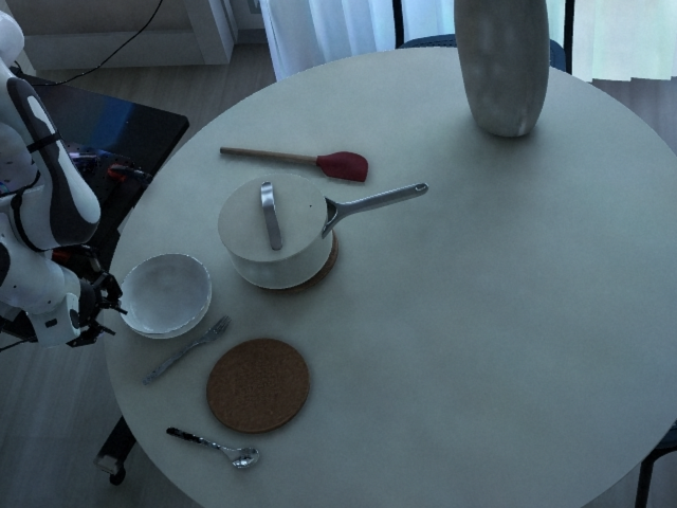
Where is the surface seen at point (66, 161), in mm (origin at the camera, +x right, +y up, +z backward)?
(-407, 138, -1613)

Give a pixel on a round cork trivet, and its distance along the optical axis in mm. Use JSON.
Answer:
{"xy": [274, 381], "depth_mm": 1883}

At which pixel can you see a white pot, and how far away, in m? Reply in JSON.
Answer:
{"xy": [337, 211], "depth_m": 1.952}

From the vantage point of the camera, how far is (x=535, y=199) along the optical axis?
2034 millimetres

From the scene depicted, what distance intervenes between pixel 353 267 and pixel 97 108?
2.502 feet

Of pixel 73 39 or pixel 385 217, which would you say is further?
pixel 73 39

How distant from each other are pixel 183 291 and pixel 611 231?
0.800 meters

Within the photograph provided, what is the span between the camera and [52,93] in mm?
2445

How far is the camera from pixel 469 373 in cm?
184.2

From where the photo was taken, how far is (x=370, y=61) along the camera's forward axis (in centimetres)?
232.2

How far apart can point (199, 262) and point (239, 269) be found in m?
0.087

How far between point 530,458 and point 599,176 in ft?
1.958

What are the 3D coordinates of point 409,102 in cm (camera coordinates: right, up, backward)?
(14.8, 31.4, -223.4)

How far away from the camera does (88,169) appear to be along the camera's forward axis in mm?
2258

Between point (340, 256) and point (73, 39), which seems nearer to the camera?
point (340, 256)

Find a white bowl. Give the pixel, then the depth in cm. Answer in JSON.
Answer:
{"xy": [183, 283], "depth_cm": 203.9}

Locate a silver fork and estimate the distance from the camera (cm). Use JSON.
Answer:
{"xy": [209, 334], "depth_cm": 197.2}

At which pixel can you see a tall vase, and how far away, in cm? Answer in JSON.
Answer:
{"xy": [516, 62], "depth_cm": 194.3}

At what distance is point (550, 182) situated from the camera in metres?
2.052

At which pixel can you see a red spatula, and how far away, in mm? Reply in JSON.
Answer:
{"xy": [335, 162], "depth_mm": 2153}

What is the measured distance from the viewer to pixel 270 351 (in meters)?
1.920

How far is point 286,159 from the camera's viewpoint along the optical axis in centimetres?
218.4

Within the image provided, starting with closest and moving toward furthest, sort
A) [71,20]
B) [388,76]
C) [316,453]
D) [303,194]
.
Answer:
[316,453] < [303,194] < [388,76] < [71,20]
